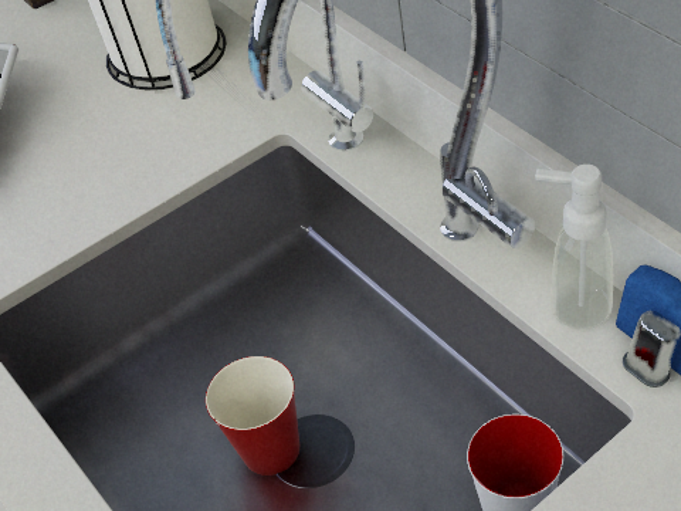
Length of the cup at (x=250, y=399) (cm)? approximately 12.8 cm
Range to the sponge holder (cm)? approximately 92.3 cm
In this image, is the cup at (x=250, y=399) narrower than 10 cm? yes
